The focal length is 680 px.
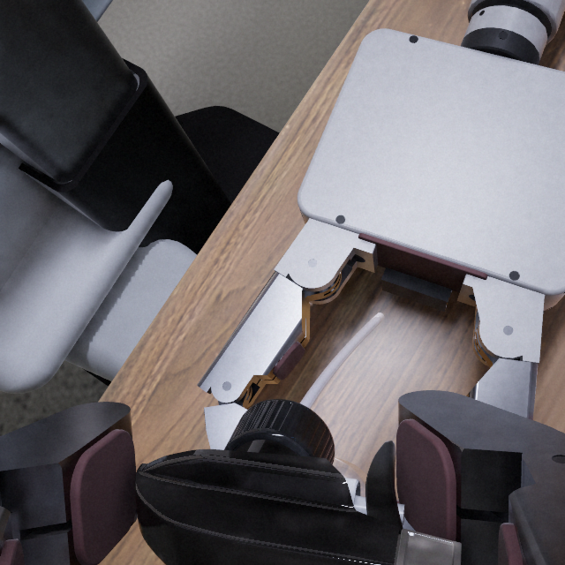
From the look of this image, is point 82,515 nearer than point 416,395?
Yes

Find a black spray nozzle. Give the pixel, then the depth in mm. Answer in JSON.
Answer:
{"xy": [274, 464], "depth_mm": 181}

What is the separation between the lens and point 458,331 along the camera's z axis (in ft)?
1.440

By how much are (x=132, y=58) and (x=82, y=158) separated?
3.483ft

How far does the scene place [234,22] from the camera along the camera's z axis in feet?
5.156

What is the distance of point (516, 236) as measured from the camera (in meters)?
0.357

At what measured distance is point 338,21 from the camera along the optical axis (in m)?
1.524

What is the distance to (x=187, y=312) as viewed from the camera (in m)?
0.475

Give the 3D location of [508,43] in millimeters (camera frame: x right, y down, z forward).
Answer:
(128, -135, 384)

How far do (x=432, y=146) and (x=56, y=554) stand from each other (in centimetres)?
29.0

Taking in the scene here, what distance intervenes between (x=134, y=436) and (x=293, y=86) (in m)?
1.178

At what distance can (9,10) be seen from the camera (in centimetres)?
47.7

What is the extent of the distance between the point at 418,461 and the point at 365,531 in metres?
0.026

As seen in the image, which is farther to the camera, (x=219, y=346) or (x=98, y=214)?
(x=98, y=214)

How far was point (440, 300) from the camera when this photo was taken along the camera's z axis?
0.395 metres

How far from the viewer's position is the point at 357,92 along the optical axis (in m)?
0.395

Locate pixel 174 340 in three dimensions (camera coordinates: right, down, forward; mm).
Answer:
(-75, 40, 471)

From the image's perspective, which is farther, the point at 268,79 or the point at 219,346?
the point at 268,79
